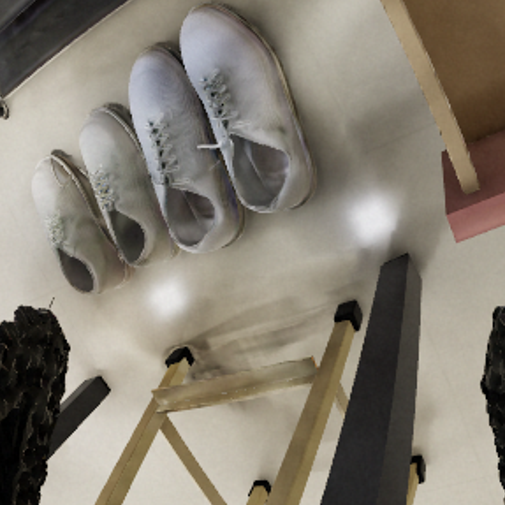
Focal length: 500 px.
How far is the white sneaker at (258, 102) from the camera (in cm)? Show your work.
Physical span: about 10.9 cm
Edges: (209, 119), (291, 91)
Apparent span = sqrt((291 - 209)^2 + (119 - 91)^2) = 87 px
Depth = focal length * physical span / apparent span = 500 * 10.9 / 87 = 62.6 cm
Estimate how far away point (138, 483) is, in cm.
96.5
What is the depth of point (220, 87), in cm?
58.3
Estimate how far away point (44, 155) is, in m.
0.773
